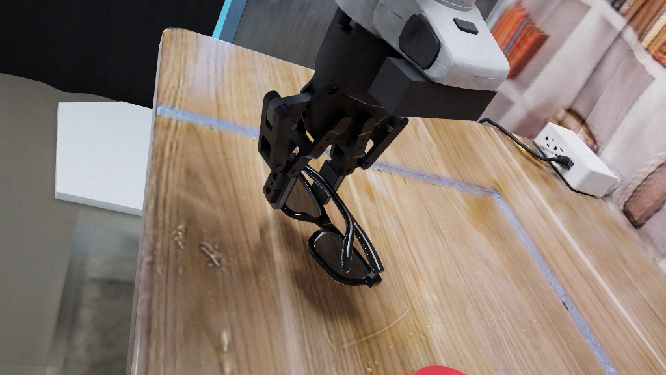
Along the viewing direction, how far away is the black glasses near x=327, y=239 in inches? I'd say 17.3 inches.
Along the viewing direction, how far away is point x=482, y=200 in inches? I'd say 28.0 inches.
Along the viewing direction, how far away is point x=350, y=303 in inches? I'd say 18.0 inches.
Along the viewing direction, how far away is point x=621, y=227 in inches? I'd say 33.2 inches.
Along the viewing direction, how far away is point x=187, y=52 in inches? I'd say 26.5 inches.
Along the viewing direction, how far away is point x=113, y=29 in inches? I'd say 71.8 inches.
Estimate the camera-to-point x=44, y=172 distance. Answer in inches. Maybe 62.3 inches.
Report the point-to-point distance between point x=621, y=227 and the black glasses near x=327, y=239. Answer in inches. 24.3 inches or so.
